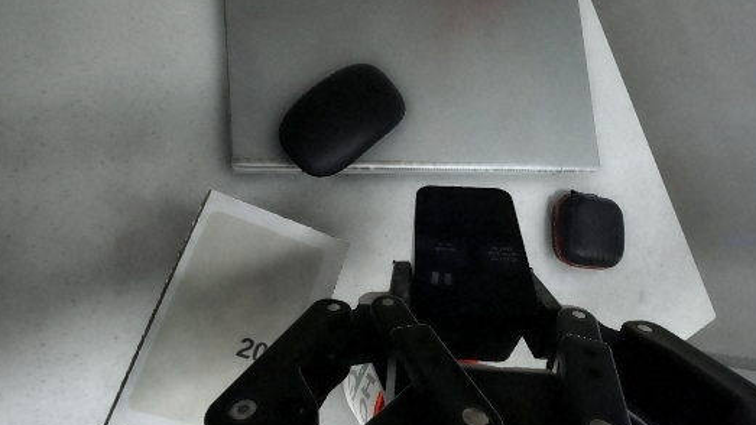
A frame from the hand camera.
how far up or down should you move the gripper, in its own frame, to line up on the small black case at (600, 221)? Down by 2.1 cm.
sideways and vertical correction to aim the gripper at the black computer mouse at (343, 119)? Left by 7.4 cm, up by 7.4 cm.
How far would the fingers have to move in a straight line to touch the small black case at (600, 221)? 25.1 cm.
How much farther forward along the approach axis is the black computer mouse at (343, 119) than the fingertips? 11.8 cm.
